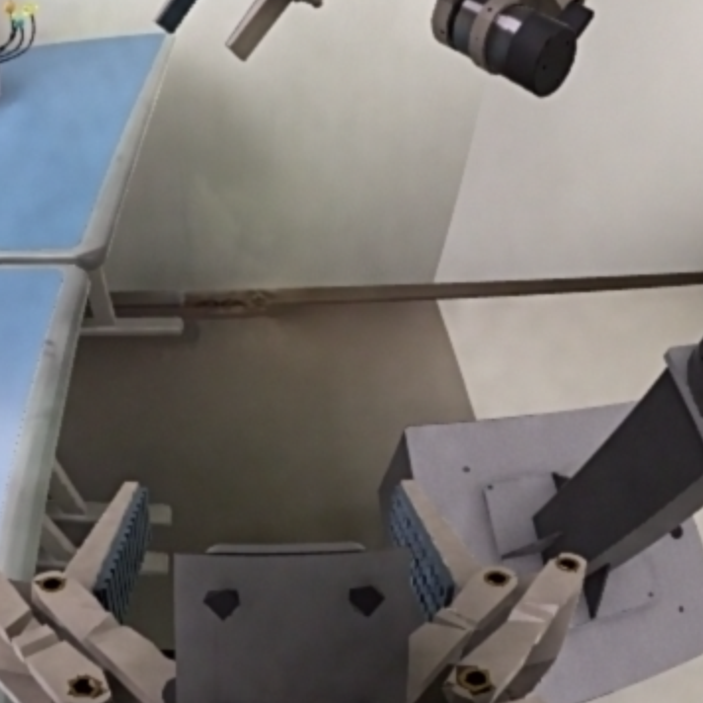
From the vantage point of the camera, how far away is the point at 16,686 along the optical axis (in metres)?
0.093

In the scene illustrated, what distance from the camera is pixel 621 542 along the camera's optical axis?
600 millimetres

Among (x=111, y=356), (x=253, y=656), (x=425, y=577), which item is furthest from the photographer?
(x=111, y=356)

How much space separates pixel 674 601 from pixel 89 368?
131.7 cm

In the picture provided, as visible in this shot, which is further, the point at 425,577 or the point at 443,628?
the point at 425,577

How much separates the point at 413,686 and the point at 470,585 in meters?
0.033

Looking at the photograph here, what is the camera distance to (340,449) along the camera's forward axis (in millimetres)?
1204

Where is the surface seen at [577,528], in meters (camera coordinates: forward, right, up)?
(0.681, 0.308, -0.243)

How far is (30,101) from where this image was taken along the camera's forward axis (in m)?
0.622

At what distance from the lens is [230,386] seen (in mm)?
1267

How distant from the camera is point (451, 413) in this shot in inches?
51.11

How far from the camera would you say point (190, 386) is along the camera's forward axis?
1.250 m

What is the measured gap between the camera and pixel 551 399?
1356 millimetres

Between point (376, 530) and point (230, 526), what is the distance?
0.293m

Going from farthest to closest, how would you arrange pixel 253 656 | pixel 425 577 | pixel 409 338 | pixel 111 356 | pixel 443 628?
pixel 409 338, pixel 111 356, pixel 425 577, pixel 443 628, pixel 253 656

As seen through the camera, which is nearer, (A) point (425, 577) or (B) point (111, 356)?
(A) point (425, 577)

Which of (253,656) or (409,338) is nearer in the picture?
(253,656)

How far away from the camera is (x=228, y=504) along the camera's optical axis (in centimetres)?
108.4

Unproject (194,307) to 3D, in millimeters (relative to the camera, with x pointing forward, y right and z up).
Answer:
(1402, -413, 114)

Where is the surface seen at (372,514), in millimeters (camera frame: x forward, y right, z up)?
(1117, 50, -339)

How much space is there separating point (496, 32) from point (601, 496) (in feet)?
1.774

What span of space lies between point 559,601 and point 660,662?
0.842 m

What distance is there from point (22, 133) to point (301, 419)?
850 mm
